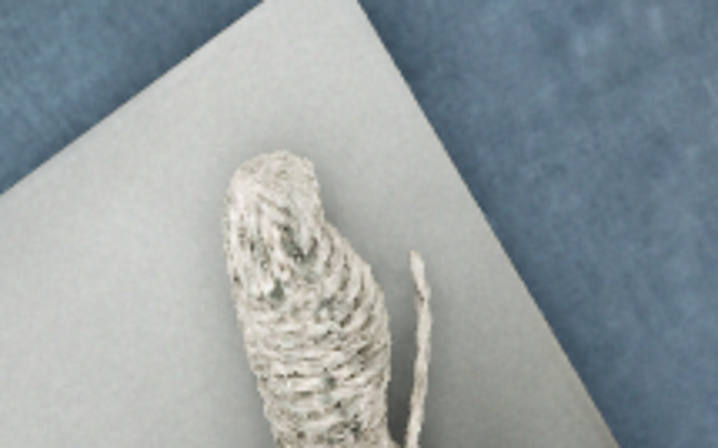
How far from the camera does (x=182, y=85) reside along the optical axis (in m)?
0.210

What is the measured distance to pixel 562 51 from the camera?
0.235 m

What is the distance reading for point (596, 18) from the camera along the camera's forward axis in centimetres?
23.6

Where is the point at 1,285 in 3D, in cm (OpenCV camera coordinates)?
(-12.2, 2.1, 20.6)

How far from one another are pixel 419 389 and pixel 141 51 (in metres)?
0.147

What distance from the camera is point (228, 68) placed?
0.211 metres

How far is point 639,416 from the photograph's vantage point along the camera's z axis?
240 millimetres

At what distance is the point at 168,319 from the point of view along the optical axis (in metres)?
0.211

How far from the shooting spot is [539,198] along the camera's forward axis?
23.6 centimetres

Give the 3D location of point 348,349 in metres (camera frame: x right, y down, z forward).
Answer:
(-0.004, 0.036, 0.181)

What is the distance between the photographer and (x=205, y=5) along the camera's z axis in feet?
0.742

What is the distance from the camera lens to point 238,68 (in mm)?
212

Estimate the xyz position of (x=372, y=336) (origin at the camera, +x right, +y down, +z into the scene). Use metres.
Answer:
(0.003, 0.033, 0.185)
